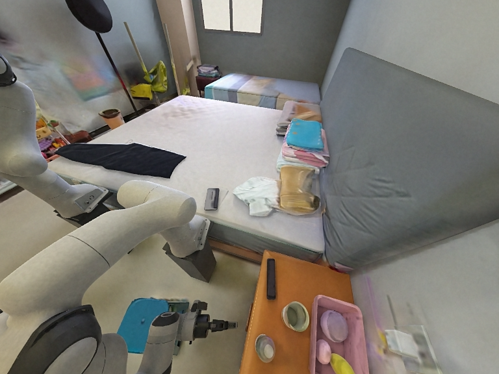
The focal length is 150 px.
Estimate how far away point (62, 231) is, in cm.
125.1
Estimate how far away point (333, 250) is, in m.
0.663
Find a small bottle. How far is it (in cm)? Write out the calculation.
Pixel: (265, 353)
Edges: (256, 352), (274, 343)
Size in the image = √((274 − 256)² + (352 − 343)²) = 20 px
Real size ≈ 5.8 cm
Depth = focal length × real size / size in the image = 150 × 5.8 / 20 = 43.5 cm
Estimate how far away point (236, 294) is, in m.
1.016
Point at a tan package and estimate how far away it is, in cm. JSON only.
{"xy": [291, 178], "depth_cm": 96.5}
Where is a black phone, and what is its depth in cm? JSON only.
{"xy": [210, 198], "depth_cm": 90.9}
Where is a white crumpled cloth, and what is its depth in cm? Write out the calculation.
Pixel: (259, 198)
Edges: (233, 194), (279, 197)
Size in the image = √((279 − 233)² + (197 − 194)²) = 46 px
Real size ≈ 28.6 cm
Depth = focal length × real size / size in the image = 150 × 28.6 / 46 = 93.3 cm
